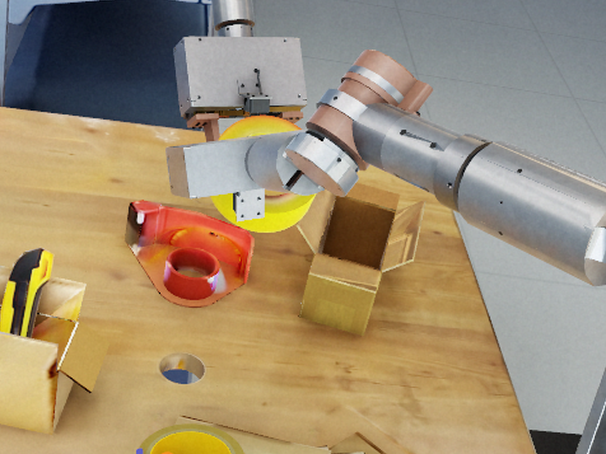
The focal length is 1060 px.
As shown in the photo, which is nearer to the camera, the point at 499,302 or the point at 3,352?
the point at 3,352

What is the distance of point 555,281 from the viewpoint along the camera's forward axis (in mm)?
2924

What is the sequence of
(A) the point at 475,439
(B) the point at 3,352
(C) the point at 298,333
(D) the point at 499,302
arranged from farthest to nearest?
1. (D) the point at 499,302
2. (C) the point at 298,333
3. (A) the point at 475,439
4. (B) the point at 3,352

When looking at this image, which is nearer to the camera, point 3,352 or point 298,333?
point 3,352

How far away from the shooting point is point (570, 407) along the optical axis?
8.208ft

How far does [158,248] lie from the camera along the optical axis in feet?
4.455

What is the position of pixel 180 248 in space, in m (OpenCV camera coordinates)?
(-0.153, 0.027, 1.315)

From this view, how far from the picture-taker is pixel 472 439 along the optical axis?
118.8 centimetres

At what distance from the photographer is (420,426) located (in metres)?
1.188

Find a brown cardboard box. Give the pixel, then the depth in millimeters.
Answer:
(367, 249), 1399 millimeters

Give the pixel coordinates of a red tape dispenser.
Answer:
(208, 254)

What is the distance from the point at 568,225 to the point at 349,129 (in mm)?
194

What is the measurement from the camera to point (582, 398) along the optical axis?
8.322ft

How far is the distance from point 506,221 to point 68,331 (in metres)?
0.586

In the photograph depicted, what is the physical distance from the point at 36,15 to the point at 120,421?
1.104 metres

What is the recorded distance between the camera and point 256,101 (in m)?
1.184

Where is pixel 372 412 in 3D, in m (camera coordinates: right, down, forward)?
(0.077, 0.207, 1.191)

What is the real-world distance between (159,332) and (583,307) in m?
1.860

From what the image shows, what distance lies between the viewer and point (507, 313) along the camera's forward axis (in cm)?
275.9
